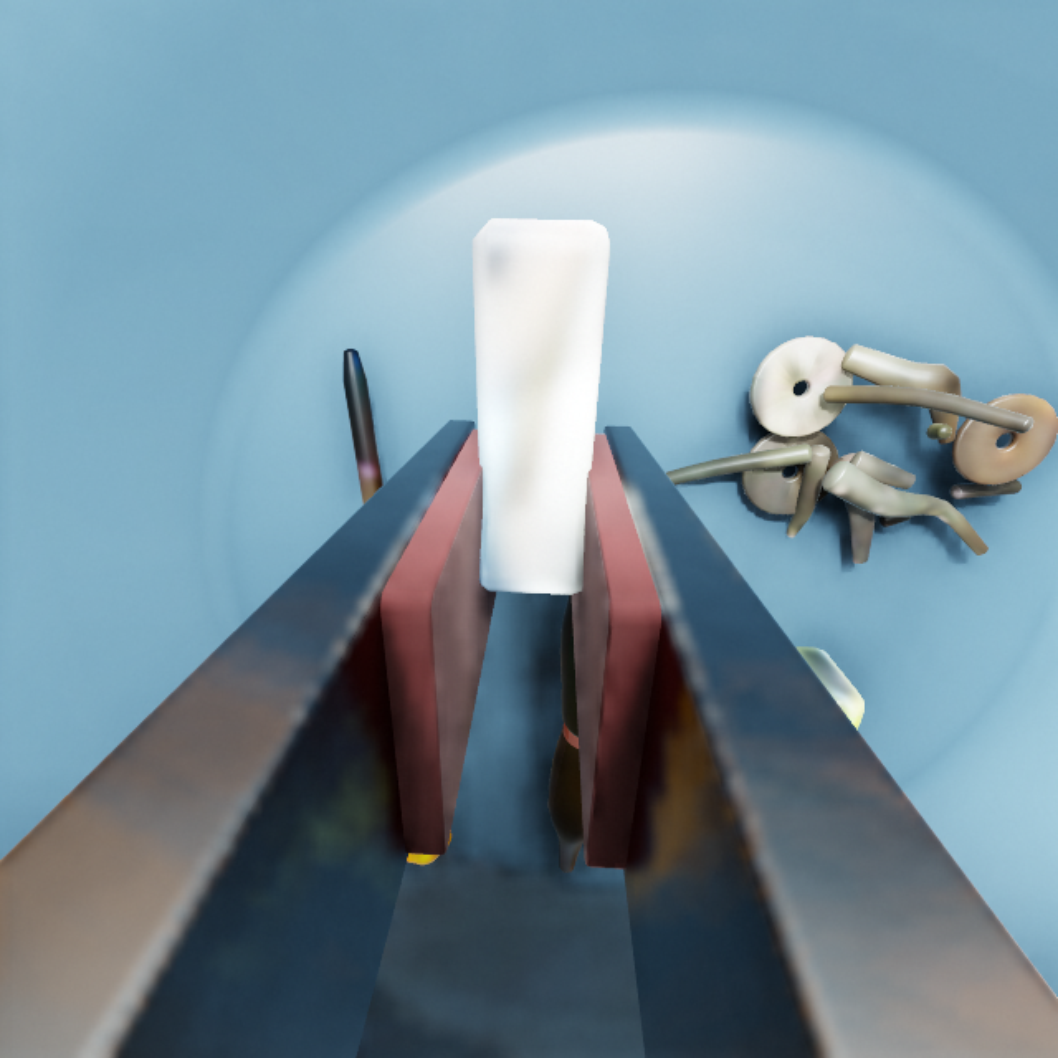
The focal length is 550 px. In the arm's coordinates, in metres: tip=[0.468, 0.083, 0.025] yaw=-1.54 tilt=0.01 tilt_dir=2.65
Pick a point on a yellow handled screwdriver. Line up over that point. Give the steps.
Yellow handled screwdriver: at (364, 422)
Spot straight below the gripper: (544, 426)
Offset right in the image ≈ -0.037 m
Offset up in the image ≈ 0.001 m
Image right, in the arm's axes = (cos(yaw), sin(yaw)) = (cos(-1.54), sin(-1.54)) = (0.031, -1.000)
Image up, in the arm's axes = (-sin(yaw), cos(yaw)) = (1.000, 0.031)
Move = offset right * image right + offset up * image up = -0.037 * (0.031, -1.000) + 0.001 * (1.000, 0.031) = (0.000, 0.037) m
Target = tip + move = (0.468, 0.083) + (0.000, 0.037) = (0.468, 0.120) m
Length of the move = sqrt(0.000^2 + 0.037^2) = 0.037 m
Lined up before moving (within 0.02 m)? 0.037 >= 0.02, so no
